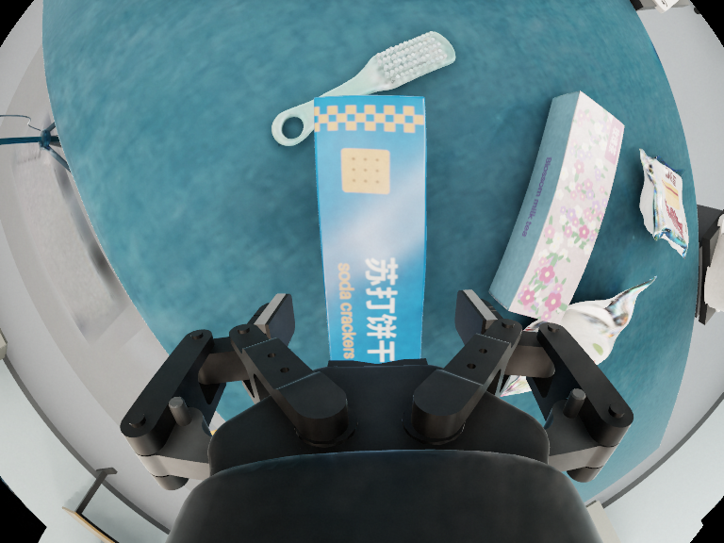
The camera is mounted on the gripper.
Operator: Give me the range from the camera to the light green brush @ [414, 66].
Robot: about 18.6 centimetres
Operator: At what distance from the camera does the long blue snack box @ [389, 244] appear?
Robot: about 13.4 centimetres
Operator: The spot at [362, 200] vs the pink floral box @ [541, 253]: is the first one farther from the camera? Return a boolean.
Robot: false
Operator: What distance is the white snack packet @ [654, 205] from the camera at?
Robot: about 17.4 centimetres
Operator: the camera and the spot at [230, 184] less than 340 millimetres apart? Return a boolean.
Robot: true
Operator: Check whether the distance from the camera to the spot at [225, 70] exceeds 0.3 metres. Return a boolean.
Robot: false
